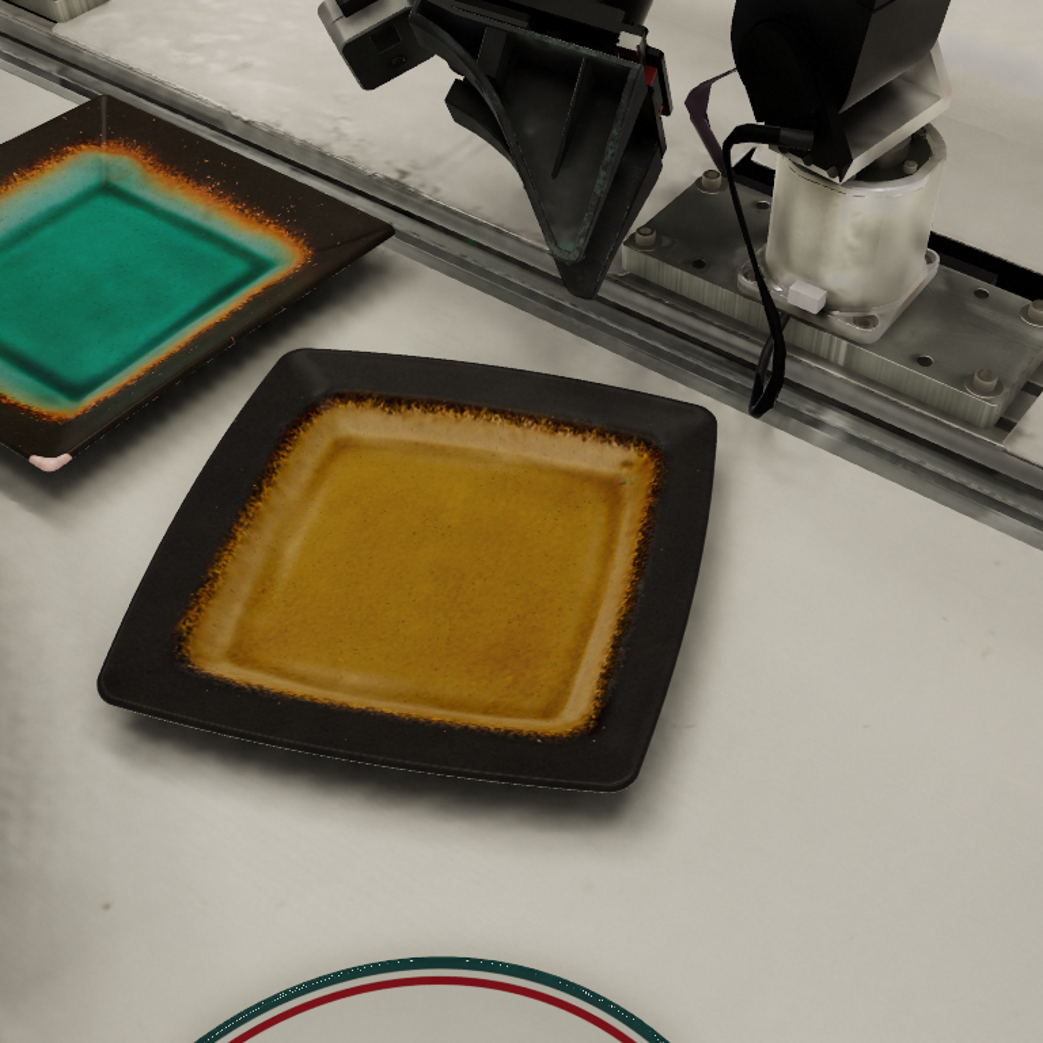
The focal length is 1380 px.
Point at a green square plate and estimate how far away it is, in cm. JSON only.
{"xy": [122, 254], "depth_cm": 67.7}
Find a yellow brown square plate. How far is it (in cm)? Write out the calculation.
Location: (466, 591)
Endpoints: (173, 517), (690, 611)
Size in pixels = √((690 - 173)² + (611 - 517)²) = 525 px
Actual size ≈ 20.3 cm
Depth = focal length · actual size / size in pixels = 1380 · 20.3 / 525 = 53.4 cm
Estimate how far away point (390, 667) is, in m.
0.511
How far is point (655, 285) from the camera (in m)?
0.679
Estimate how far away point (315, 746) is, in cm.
46.4
